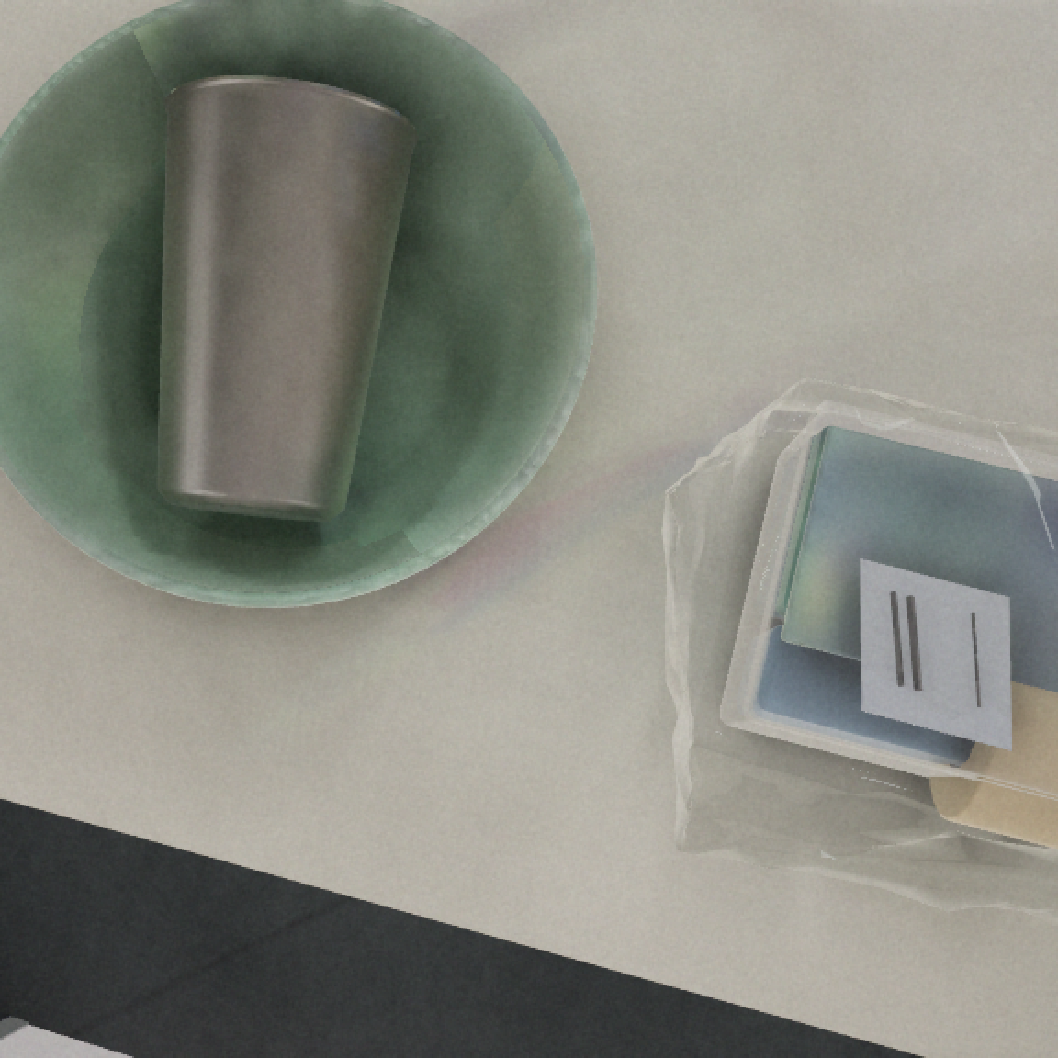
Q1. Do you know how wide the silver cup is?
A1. 0.048 meters

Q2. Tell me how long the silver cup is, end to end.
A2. 0.092 meters

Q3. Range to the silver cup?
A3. 0.311 meters

